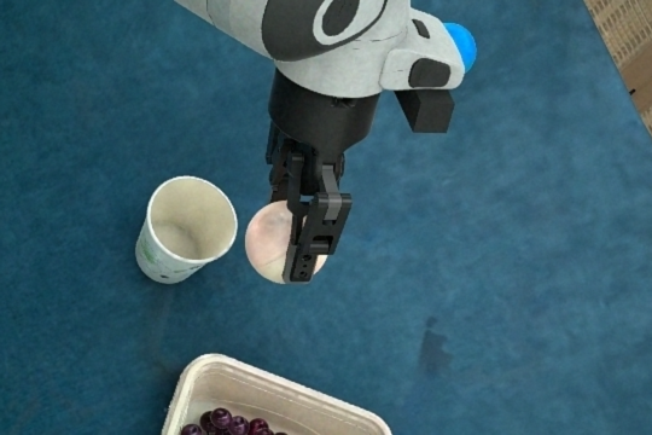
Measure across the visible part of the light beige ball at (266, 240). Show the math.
Physical size ≈ 5.3 cm
Opposite edges: (263, 275), (271, 203)
Size in the image = √((271 − 263)² + (275 − 203)²) = 72 px
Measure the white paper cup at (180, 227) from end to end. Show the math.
Physical size ≈ 7.1 cm
Opposite edges: (156, 188), (203, 264)
Size in the image = √((203 − 156)² + (264 − 188)²) = 89 px
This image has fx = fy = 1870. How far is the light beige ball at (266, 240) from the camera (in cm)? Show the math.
Distance = focal length × physical size ÷ size in the image = 1870 × 5.3 ÷ 72 = 137.7 cm
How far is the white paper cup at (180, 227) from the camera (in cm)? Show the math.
Distance = focal length × physical size ÷ size in the image = 1870 × 7.1 ÷ 89 = 149.2 cm
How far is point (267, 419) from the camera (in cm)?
151.6
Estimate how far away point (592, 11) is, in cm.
240.3
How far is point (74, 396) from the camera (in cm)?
147.3
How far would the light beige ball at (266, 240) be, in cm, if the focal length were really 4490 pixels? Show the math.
Distance = focal length × physical size ÷ size in the image = 4490 × 5.3 ÷ 72 = 330.5 cm
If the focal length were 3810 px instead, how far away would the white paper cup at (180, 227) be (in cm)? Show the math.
Distance = focal length × physical size ÷ size in the image = 3810 × 7.1 ÷ 89 = 303.9 cm
